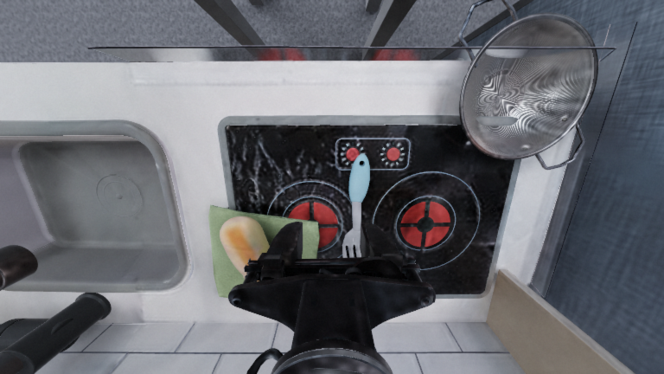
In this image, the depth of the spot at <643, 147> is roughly 0.210 m.
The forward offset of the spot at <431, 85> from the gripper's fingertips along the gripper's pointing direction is 0.050 m.
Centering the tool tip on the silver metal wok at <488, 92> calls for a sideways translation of 0.136 m right.
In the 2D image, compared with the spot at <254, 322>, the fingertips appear higher.
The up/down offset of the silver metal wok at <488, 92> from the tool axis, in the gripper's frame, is 0.112 m up.
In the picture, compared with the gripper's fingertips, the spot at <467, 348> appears lower.
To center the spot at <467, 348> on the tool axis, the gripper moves 0.142 m right and 0.142 m down.
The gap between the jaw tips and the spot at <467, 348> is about 0.202 m.
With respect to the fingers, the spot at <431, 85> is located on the right.
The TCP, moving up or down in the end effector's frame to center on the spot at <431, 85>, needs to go 0.118 m up.
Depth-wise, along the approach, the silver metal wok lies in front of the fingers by 0.046 m.
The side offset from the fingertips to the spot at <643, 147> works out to 0.302 m right.
